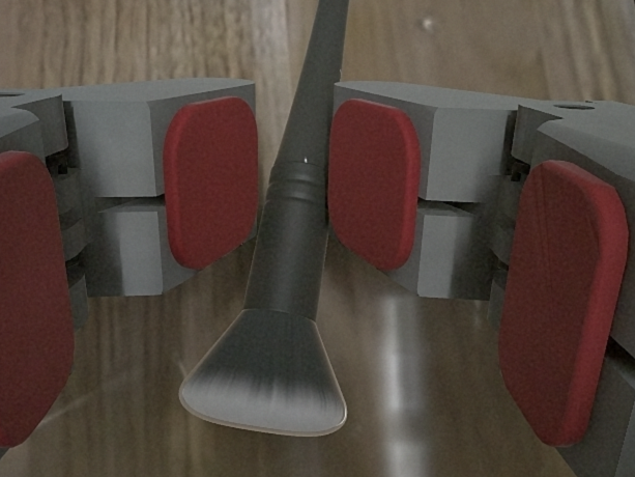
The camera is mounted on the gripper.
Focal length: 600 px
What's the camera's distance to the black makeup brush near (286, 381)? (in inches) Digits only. 4.7
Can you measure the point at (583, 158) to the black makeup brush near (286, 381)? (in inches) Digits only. 2.9
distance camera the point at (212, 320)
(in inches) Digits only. 6.8
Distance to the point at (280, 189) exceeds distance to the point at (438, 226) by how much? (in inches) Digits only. 1.5
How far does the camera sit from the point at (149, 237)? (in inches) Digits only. 4.1
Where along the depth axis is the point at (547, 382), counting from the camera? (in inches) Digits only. 2.6
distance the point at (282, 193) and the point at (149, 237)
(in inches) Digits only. 1.8
